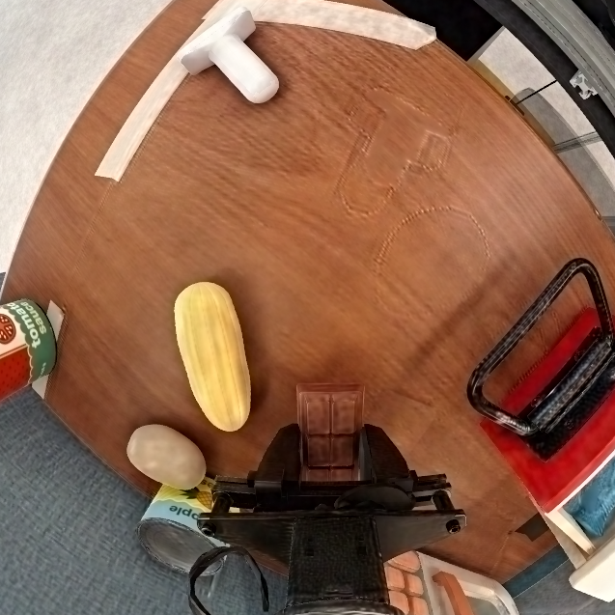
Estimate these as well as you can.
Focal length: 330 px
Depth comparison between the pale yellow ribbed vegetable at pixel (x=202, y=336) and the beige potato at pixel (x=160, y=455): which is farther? The beige potato
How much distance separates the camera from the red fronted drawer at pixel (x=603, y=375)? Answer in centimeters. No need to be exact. About 13 centimetres
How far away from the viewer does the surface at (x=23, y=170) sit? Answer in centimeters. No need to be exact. About 84 centimetres
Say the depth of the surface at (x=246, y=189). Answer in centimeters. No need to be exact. About 17 centimetres
